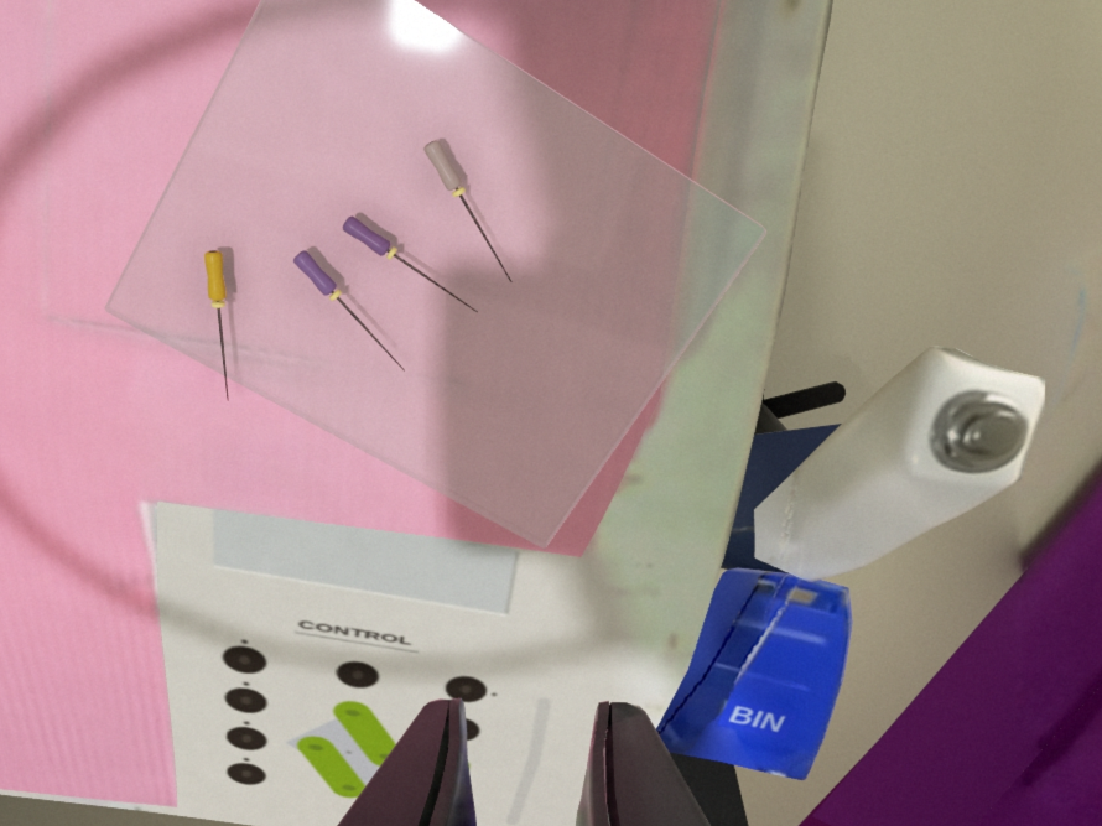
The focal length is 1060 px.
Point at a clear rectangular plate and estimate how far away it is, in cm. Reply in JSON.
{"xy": [360, 112], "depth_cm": 21.7}
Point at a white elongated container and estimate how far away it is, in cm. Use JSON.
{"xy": [868, 477], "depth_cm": 28.1}
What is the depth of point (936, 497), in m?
0.27
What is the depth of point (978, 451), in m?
0.25
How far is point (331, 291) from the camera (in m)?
0.23
